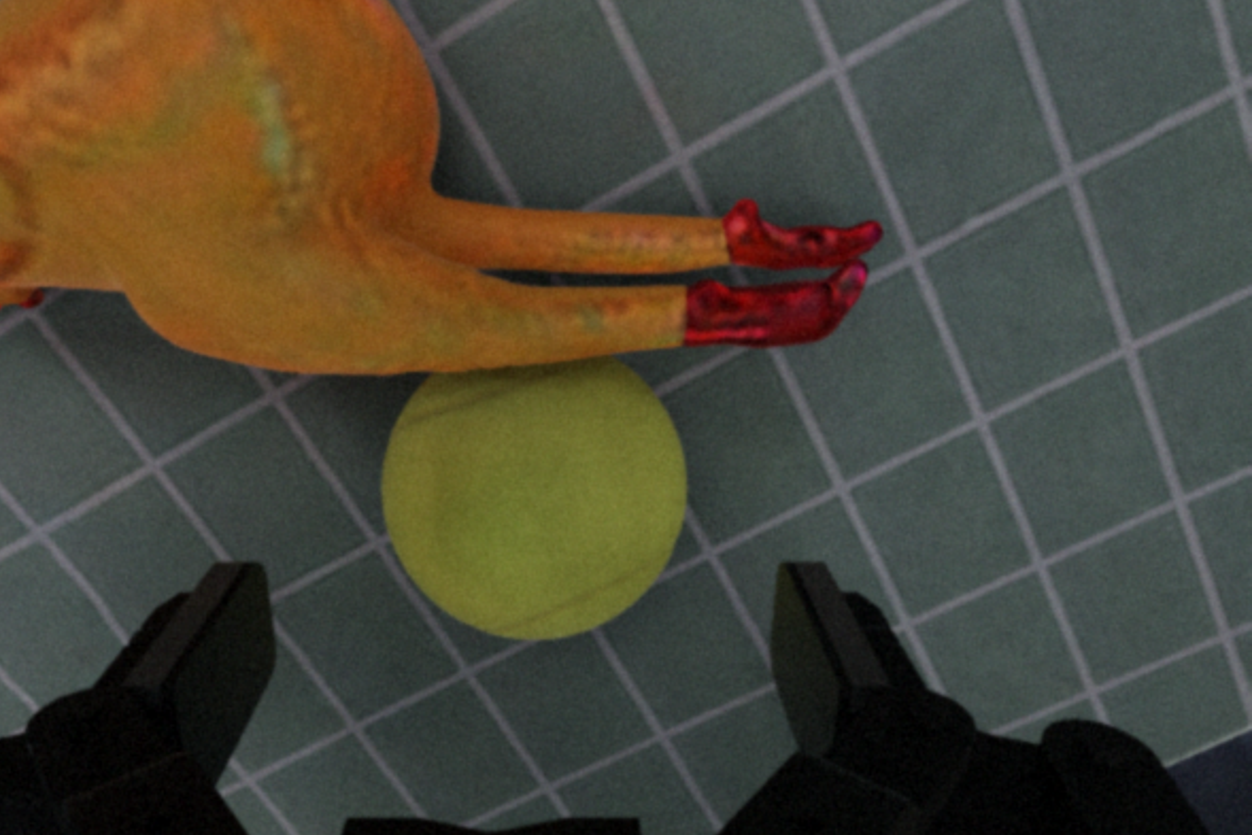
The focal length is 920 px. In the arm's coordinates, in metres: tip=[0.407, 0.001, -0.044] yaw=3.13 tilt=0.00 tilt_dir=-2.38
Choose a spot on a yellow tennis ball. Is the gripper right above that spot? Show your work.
Yellow tennis ball: at (517, 530)
Going straight down, the gripper lands at: (527, 556)
Error right in the image ≈ -0.002 m
Error up in the image ≈ 0.005 m
Image right, in the arm's axes = (cos(yaw), sin(yaw)) = (cos(3.13), sin(3.13)) = (-1.000, 0.012)
Image up, in the arm's axes = (-sin(yaw), cos(yaw)) = (-0.012, -1.000)
Move = error right × image right + error up × image up = -0.002 × (-1.000, 0.012) + 0.005 × (-0.012, -1.000) = (0.002, -0.005) m
New position = tip + move = (0.407, 0.001) + (0.002, -0.005) = (0.409, -0.004) m
Distance to move = √(0.002² + (-0.005)²) = 0.005 m
Lined up (within 0.02 m)? 0.005 < 0.02, so yes
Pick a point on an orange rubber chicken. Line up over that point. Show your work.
Orange rubber chicken: at (258, 207)
Going straight down, the gripper lands at: (527, 556)
Error right in the image ≈ -0.044 m
Error up in the image ≈ 0.063 m
Image right, in the arm's axes = (cos(yaw), sin(yaw)) = (cos(3.13), sin(3.13)) = (-1.000, 0.012)
Image up, in the arm's axes = (-sin(yaw), cos(yaw)) = (-0.012, -1.000)
Move = error right × image right + error up × image up = -0.044 × (-1.000, 0.012) + 0.063 × (-0.012, -1.000) = (0.043, -0.064) m
New position = tip + move = (0.407, 0.001) + (0.043, -0.064) = (0.450, -0.063) m
Distance to move = √(0.043² + (-0.064)²) = 0.077 m
Lined up before moving (within 0.02 m)? 0.077 ≥ 0.02, so no
